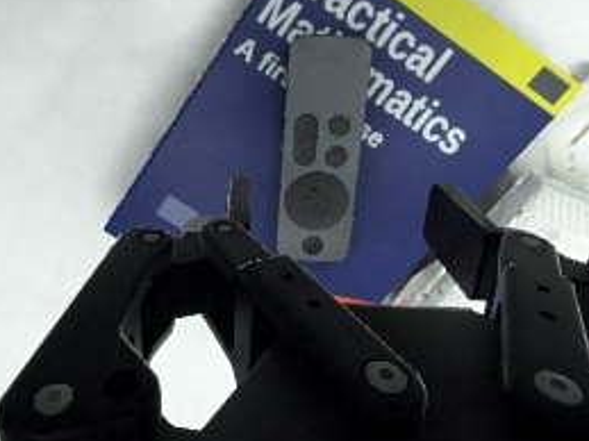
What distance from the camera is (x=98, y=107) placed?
290 millimetres

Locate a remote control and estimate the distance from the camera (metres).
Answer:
(328,185), 0.279 metres

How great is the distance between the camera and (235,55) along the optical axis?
0.244 meters

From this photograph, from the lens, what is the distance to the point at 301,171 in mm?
273

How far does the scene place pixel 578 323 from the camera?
94 millimetres

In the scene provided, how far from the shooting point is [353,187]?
11.10 inches

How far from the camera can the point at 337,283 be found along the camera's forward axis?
12.69 inches

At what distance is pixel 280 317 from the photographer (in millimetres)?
87

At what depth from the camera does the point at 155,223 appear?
0.941 ft

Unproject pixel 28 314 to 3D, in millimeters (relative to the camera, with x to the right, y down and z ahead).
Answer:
(-226, 72, 361)

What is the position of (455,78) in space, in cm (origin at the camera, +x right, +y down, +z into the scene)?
(8.6, -8.6, 26.7)
